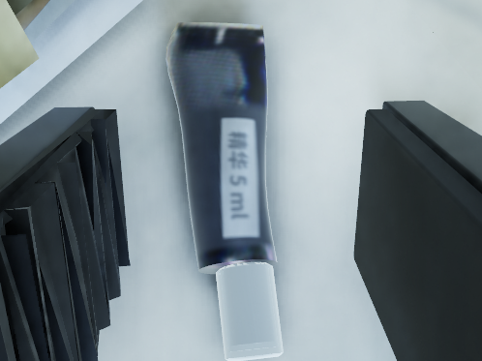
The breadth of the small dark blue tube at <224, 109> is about 2.0 cm.
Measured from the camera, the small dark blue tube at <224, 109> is 12.1 cm away.
